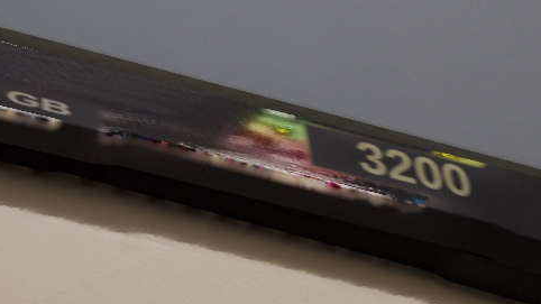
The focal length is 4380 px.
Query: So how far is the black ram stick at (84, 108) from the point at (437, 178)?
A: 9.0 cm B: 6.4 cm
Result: B
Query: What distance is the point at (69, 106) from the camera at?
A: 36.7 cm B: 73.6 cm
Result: B
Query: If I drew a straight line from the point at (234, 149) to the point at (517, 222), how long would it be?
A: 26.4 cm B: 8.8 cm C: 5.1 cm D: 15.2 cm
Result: C
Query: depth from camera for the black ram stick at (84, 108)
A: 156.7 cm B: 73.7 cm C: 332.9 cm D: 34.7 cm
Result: B
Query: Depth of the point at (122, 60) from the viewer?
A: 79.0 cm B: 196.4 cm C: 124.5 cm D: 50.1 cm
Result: A
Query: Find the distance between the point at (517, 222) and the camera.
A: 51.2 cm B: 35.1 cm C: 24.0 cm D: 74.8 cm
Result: D
